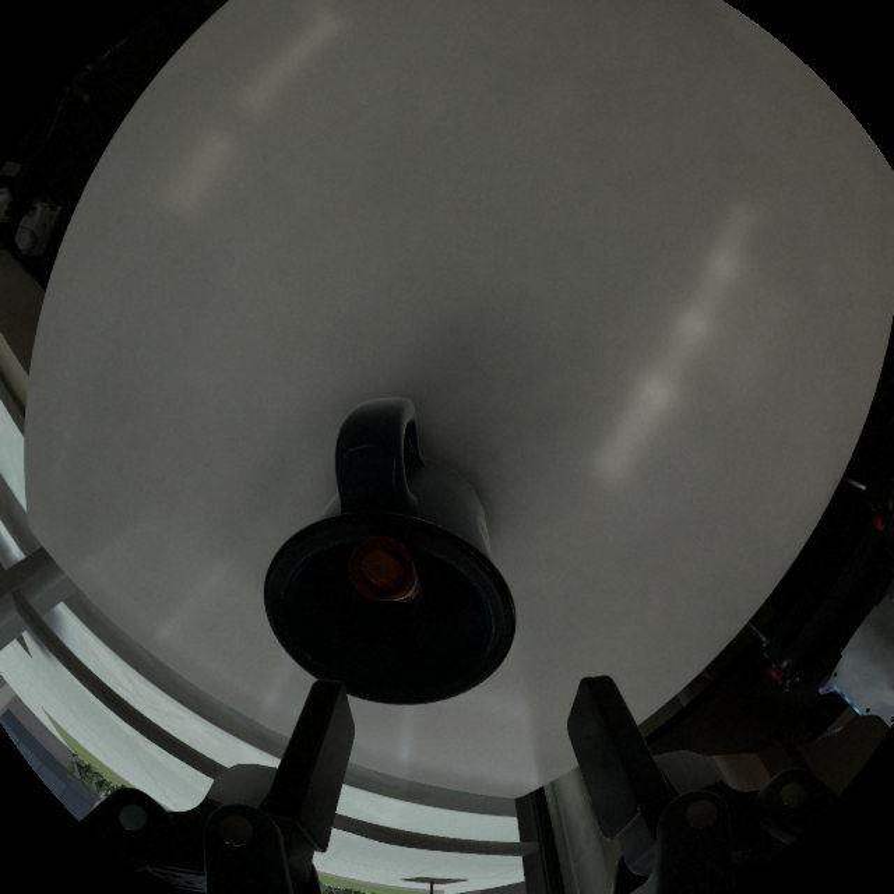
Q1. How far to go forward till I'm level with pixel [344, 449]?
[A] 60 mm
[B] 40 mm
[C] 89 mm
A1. [A] 60 mm

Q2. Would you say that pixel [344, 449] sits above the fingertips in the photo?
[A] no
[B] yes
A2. [B] yes

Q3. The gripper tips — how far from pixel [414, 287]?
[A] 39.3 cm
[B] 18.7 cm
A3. [B] 18.7 cm

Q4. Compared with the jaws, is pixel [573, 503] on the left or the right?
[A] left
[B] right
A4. [B] right

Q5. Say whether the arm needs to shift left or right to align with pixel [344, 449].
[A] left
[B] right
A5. [A] left

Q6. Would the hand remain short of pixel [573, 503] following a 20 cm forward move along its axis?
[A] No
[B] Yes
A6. [A] No

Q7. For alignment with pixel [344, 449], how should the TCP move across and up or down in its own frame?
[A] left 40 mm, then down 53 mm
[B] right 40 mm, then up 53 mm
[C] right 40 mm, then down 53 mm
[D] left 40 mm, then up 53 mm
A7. [D] left 40 mm, then up 53 mm

